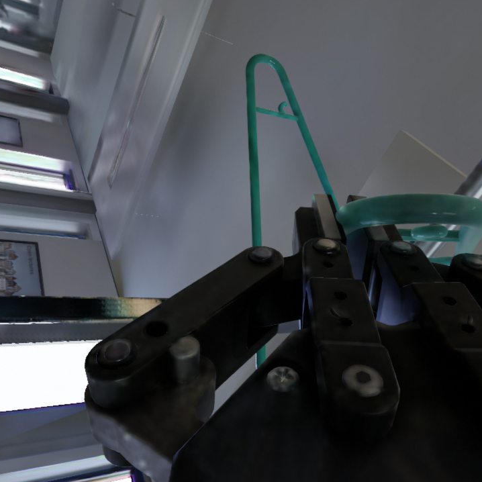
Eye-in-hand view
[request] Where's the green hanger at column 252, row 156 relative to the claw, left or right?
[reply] Left.
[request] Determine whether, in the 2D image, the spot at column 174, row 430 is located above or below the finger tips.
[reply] Below.
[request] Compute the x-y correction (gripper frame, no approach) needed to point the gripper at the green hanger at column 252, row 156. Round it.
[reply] Left 3 centimeters, then down 6 centimeters.
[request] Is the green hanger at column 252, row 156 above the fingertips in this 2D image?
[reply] Yes.
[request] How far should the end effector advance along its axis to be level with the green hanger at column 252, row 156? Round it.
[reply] 25 centimeters.
